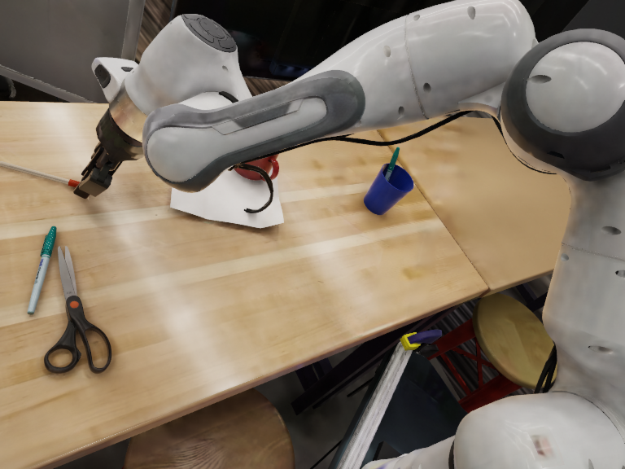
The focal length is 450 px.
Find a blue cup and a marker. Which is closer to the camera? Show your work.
Blue cup: pixel (379, 204), depth: about 99.5 cm
Marker: pixel (41, 265), depth: about 62.1 cm
Comparison: 62.1 < 99.5
Answer: marker
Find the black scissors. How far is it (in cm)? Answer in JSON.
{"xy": [77, 317], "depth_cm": 59.8}
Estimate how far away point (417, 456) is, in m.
0.58
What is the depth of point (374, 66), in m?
0.44
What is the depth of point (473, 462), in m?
0.39
